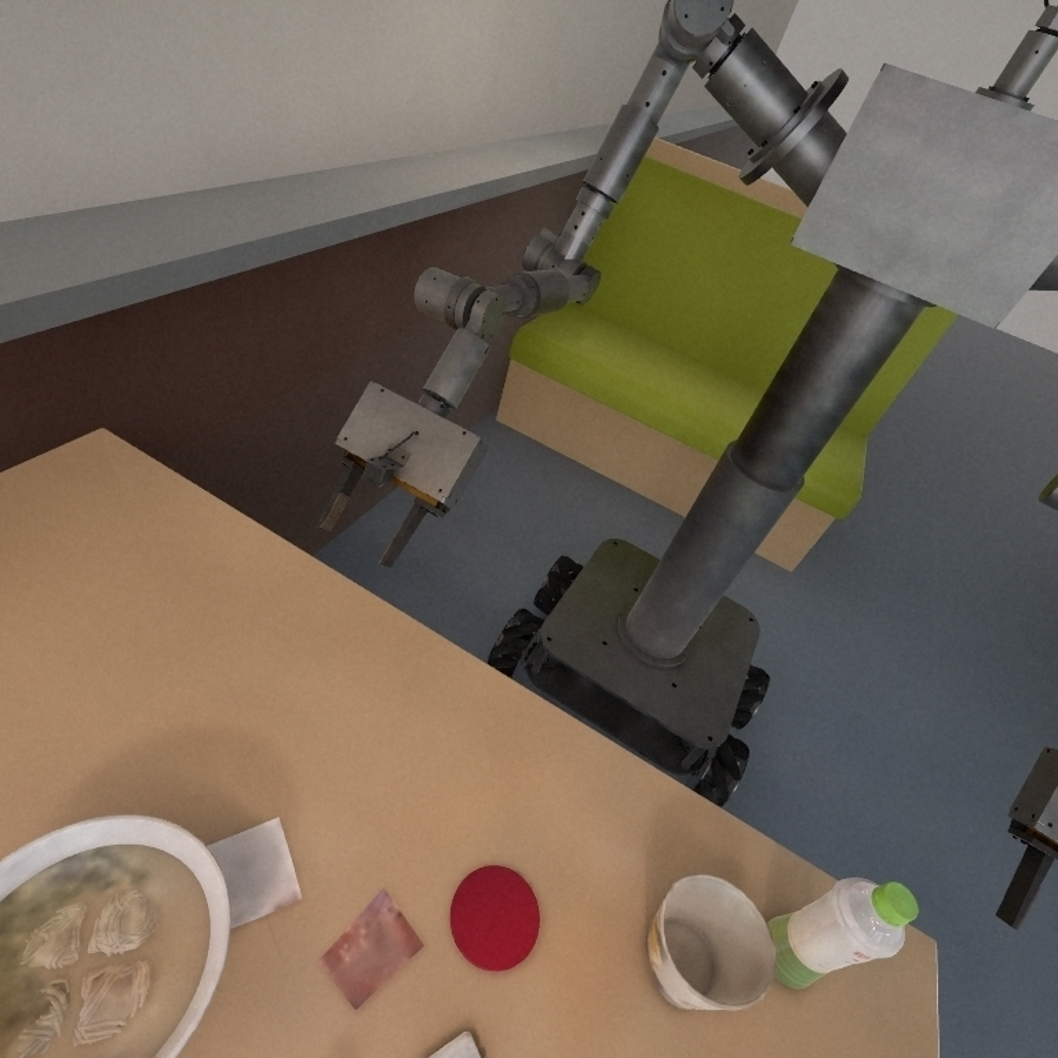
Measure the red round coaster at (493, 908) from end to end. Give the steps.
Physical size ≈ 9.2 cm
Opposite edges: (450, 918), (540, 918)
Apparent size = 540 - 450 = 90 px
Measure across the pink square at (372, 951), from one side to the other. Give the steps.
Physical size ≈ 5.9 cm
Opposite edges: (349, 927), (393, 973)
Apparent size = √((393 - 349)² + (973 - 927)²) = 64 px
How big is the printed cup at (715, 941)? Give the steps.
Physical size ≈ 12.2 cm
Opposite edges: (646, 941), (774, 941)
Apparent size = 774 - 646 = 128 px
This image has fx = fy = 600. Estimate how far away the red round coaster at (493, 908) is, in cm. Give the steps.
Distance from the camera = focal length · physical size / apparent size = 600 · 9.2 / 90 = 61.3 cm
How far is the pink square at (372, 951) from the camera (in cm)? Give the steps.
Distance from the camera = focal length · physical size / apparent size = 600 · 5.9 / 64 = 55.3 cm
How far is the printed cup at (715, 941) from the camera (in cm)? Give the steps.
Distance from the camera = focal length · physical size / apparent size = 600 · 12.2 / 128 = 57.2 cm
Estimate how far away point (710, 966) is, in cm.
62.7
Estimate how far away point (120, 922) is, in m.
0.482
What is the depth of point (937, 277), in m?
0.807
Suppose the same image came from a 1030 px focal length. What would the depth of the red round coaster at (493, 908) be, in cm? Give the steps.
Distance from the camera = focal length · physical size / apparent size = 1030 · 9.2 / 90 = 105.3 cm
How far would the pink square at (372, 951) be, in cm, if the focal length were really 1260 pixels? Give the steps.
Distance from the camera = focal length · physical size / apparent size = 1260 · 5.9 / 64 = 116.2 cm
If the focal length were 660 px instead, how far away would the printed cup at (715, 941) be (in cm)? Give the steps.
Distance from the camera = focal length · physical size / apparent size = 660 · 12.2 / 128 = 62.9 cm
